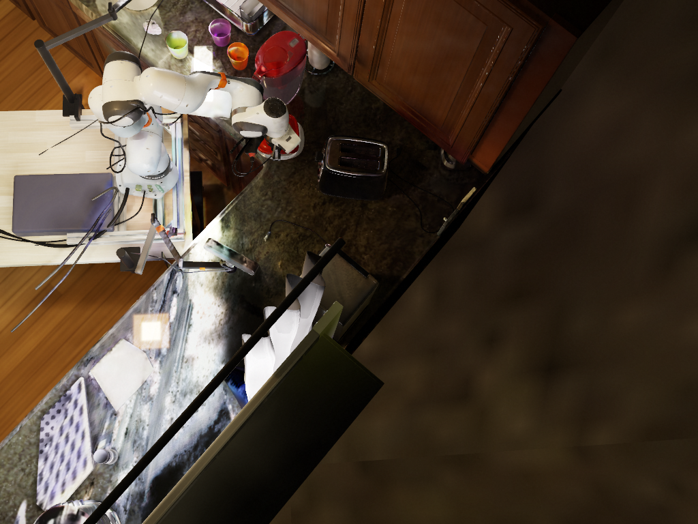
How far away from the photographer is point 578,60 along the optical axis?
82.96 inches

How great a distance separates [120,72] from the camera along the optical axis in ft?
7.083

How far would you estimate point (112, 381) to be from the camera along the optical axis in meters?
2.565

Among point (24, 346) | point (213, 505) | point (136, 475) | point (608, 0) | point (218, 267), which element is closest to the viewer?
point (136, 475)

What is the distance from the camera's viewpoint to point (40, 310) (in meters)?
3.515

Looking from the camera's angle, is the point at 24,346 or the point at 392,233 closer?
the point at 392,233

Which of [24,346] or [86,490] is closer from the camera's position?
[86,490]

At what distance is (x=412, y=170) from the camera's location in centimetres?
284.5

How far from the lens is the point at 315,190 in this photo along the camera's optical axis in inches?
110.09

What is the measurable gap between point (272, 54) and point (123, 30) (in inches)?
26.51

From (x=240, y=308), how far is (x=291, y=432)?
4.298ft

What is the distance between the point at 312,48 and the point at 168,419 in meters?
1.396

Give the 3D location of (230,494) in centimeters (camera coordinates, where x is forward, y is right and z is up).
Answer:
(135.6, -21.1, -41.1)

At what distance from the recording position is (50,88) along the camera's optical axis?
3.798 meters

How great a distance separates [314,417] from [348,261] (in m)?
0.295

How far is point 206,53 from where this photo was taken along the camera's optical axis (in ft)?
9.527

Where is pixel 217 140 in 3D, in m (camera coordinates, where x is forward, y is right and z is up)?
(3.125, -0.536, 0.494)

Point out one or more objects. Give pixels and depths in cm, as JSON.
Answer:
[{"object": "orange cup", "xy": [240, 52], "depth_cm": 288.6}, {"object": "black toaster", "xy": [368, 170], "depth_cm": 263.6}, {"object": "white patterned slab", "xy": [71, 447], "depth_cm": 248.1}, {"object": "white napkin", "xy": [125, 374], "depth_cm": 257.3}]
